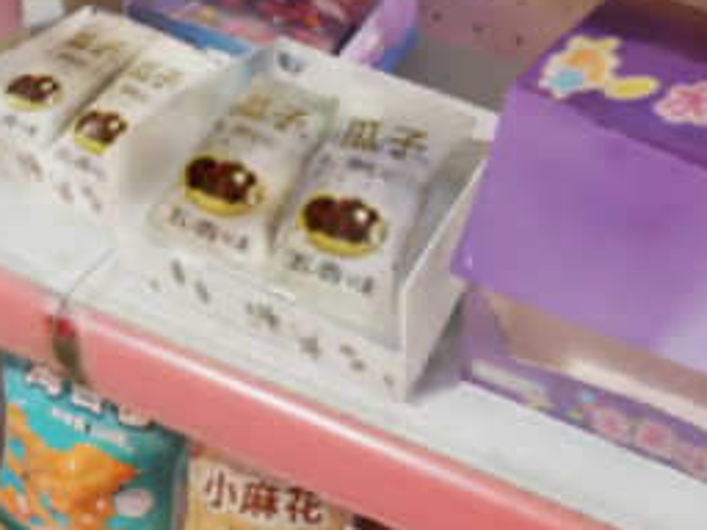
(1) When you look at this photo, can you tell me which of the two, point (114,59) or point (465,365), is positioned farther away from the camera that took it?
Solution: Point (114,59).
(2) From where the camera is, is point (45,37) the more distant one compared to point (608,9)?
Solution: Yep.
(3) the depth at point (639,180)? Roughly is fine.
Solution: 52cm.
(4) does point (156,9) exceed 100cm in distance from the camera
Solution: Nope.
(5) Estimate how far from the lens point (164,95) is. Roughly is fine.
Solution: 66cm.
